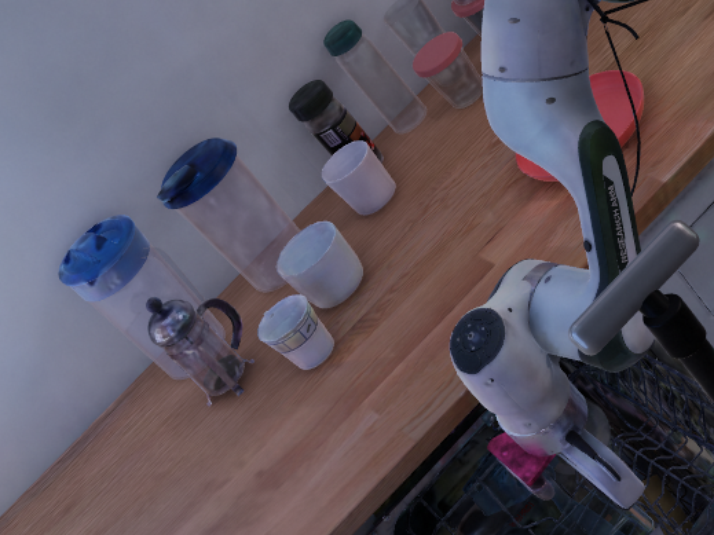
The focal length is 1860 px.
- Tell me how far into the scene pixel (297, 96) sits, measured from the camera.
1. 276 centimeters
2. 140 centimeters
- 1
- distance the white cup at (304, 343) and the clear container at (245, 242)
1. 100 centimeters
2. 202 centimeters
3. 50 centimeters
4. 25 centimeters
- 4
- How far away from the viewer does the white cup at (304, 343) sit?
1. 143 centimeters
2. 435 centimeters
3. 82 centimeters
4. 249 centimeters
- 4
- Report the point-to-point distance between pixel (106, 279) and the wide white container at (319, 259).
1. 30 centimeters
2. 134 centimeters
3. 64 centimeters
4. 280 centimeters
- 1
